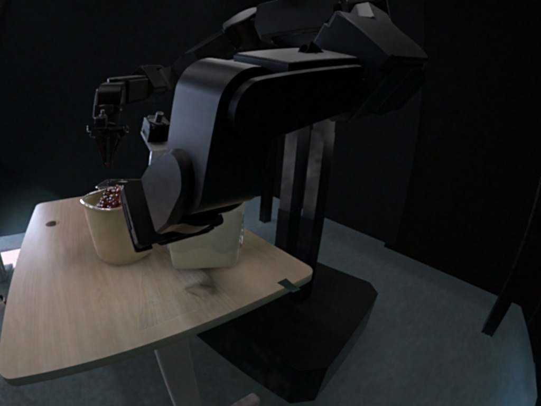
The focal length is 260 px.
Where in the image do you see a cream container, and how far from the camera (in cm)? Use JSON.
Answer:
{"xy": [93, 197], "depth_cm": 48.6}

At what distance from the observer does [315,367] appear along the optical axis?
0.654 metres

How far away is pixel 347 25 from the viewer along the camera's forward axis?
0.204m

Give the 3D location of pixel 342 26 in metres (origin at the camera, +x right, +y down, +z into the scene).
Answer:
(0.070, -0.172, 0.208)

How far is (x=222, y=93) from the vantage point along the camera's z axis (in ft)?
0.451

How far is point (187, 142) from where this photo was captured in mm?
168

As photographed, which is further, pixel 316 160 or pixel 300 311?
pixel 300 311

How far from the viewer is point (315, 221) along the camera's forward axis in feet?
2.760

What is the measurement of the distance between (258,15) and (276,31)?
0.324 feet

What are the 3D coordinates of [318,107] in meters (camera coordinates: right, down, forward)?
(0.037, -0.075, 0.193)

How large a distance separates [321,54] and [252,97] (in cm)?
10.6

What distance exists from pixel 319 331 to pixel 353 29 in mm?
852

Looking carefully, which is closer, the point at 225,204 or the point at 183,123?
the point at 183,123

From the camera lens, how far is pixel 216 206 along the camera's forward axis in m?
0.189

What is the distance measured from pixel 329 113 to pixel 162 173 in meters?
0.144

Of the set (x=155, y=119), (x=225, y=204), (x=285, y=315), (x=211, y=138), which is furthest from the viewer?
(x=285, y=315)

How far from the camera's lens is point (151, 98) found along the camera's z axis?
73.4 centimetres

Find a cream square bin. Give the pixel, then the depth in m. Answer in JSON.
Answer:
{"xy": [211, 261], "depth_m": 0.497}

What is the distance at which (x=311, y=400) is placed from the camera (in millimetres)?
712
